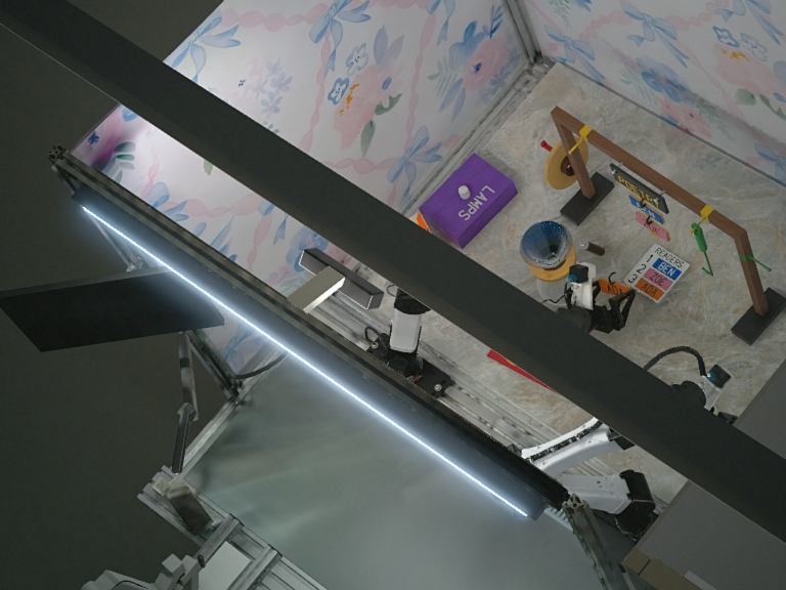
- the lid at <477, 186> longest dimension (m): 0.2
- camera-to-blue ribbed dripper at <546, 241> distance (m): 4.5
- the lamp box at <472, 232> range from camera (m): 4.7
